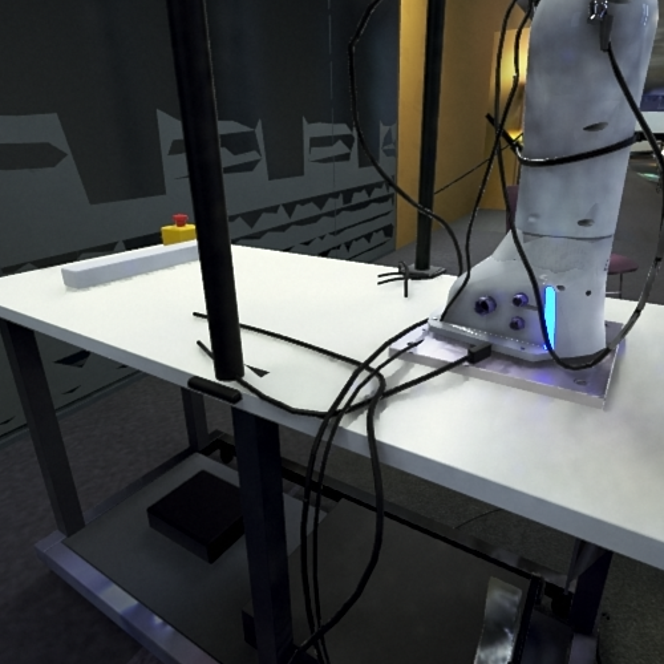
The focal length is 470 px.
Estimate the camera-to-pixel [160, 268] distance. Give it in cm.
It's roughly 104.6 cm from the lens.
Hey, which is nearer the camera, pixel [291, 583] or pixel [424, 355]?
Pixel [424, 355] is in front.
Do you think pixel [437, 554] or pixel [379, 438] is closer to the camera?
The nearer one is pixel [379, 438].
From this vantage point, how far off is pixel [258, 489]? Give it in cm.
It's about 68.2 cm away.
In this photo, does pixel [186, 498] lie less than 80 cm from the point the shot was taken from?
no
